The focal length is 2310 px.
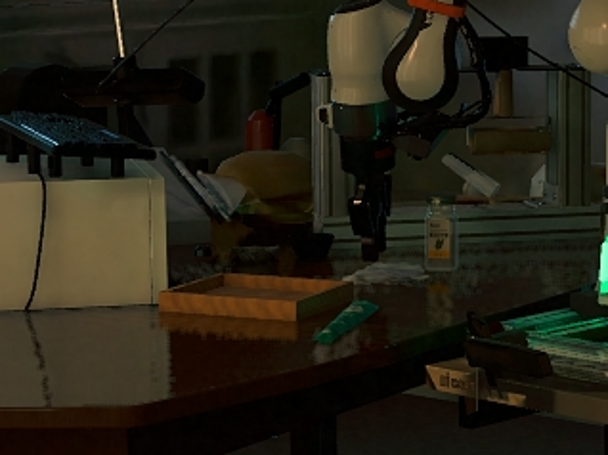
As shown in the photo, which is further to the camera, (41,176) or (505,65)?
(505,65)

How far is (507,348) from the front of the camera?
2.653 m

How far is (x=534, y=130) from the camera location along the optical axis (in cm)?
359.5

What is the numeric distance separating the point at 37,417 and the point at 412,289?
2.726ft

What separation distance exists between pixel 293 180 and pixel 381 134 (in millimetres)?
792

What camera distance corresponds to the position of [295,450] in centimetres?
422.3

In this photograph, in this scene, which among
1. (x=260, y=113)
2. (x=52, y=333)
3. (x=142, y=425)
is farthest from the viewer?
(x=260, y=113)

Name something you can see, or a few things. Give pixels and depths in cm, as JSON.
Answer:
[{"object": "wooden tray wall", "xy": [226, 308], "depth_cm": 298.2}, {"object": "black backlit keyboard", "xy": [88, 146], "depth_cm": 290.1}, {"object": "crumpled cloth", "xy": [369, 274], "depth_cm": 323.3}]

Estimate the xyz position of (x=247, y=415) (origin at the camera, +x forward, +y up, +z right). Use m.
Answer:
(2.735, -0.222, -0.067)

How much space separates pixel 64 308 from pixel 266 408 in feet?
1.340

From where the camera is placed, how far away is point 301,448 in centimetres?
421.6

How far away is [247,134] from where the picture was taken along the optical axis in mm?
4223

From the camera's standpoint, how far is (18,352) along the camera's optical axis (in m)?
2.761

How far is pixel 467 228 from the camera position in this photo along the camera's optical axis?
357.2 cm

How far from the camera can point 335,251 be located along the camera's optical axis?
11.542ft

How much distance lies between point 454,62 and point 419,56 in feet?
0.152

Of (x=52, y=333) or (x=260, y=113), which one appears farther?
(x=260, y=113)

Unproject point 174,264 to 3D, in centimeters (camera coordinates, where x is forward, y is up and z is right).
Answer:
(341.0, -5.5, -18.9)
